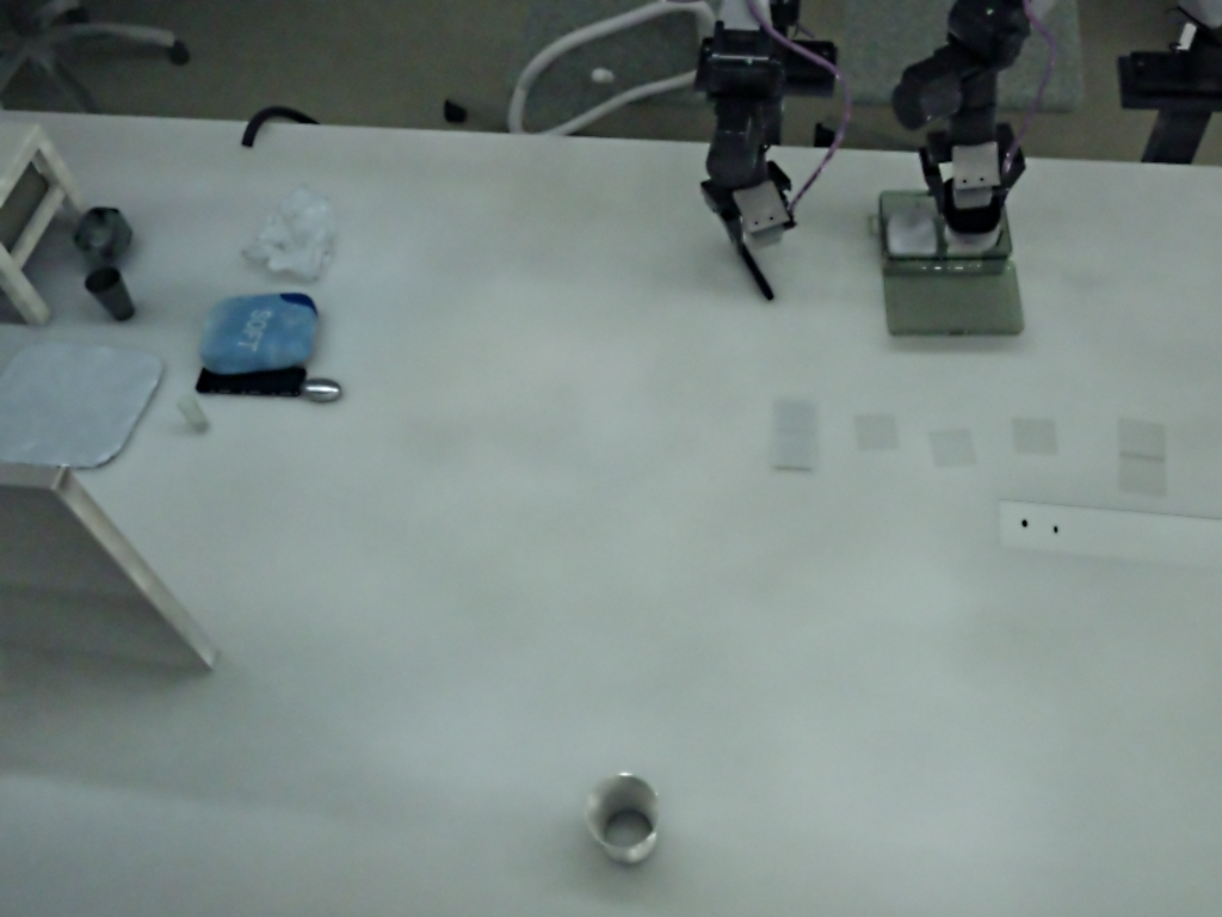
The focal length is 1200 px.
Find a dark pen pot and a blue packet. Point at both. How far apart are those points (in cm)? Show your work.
Dark pen pot: at (113, 295), depth ≈ 160.8 cm
Blue packet: at (251, 326), depth ≈ 156.4 cm
Difference in the image plane ≈ 20.3 cm
Depth difference = 160.8 - 156.4 = 4.4 cm
Distance = √(difference in the image plane² + depth difference²) = √(20.3² + 4.4²) = 20.8 cm
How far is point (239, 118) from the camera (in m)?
3.040
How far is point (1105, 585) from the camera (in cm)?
131.6
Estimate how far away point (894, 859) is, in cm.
117.3
